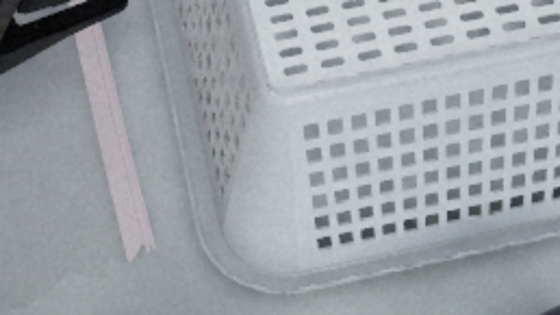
What's the depth of pixel (448, 1) in this frame? Give it in cm. Number only.
51.0
Which is closer: pixel (287, 27), pixel (354, 122)?
pixel (287, 27)
Distance between pixel (539, 266) and pixel (144, 259) please
Give it in cm. Number only.
18.8
Tell me how far into the scene pixel (522, 240) sits, measured from the camera. Give it in cm. Number only.
55.3
Estimate how far from the lens pixel (144, 259) is. Give it in cm. Number only.
56.8
what is distance of pixel (337, 27) to the camera
Give it in cm. Number only.
50.6
